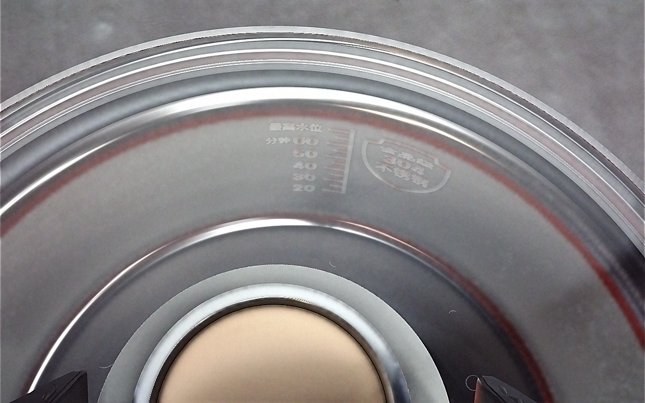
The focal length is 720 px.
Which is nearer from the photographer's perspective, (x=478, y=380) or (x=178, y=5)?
(x=478, y=380)

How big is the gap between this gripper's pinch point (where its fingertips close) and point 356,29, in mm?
280

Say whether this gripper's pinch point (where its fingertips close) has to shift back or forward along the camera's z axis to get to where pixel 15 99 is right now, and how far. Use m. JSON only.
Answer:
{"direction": "forward", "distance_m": 0.061}

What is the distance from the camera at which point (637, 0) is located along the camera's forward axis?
0.395m

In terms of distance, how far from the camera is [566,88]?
36.9cm

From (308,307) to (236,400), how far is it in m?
0.020

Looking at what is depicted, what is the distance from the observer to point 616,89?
370mm

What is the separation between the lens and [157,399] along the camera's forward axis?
114mm

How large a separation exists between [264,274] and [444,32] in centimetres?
26.5

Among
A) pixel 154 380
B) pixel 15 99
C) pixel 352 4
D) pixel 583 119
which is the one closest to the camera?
pixel 154 380

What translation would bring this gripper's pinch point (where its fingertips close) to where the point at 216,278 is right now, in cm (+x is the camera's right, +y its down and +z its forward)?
(-1.5, -2.1, 1.8)

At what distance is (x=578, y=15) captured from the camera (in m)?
0.389

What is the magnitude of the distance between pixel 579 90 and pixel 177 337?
307 millimetres

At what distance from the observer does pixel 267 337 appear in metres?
0.116

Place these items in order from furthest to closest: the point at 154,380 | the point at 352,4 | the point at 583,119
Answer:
1. the point at 352,4
2. the point at 583,119
3. the point at 154,380

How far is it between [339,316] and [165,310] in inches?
1.73

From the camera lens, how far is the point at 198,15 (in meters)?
0.379

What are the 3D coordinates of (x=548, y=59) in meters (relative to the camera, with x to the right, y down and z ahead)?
(0.119, -0.074, 0.376)

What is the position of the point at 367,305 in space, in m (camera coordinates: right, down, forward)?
(0.009, 0.021, 0.148)

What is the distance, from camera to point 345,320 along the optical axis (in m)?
0.119

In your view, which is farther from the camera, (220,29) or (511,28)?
(511,28)

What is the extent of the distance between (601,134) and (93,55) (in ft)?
0.854

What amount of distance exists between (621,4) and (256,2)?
20.0 cm

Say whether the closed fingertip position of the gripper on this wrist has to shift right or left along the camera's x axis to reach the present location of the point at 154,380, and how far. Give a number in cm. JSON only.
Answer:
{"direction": "left", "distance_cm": 2.0}

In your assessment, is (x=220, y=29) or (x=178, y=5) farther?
(x=178, y=5)

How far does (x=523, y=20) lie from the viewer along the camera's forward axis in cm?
38.6

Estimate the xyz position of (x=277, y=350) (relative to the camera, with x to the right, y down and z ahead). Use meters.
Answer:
(-0.007, 0.024, 0.115)
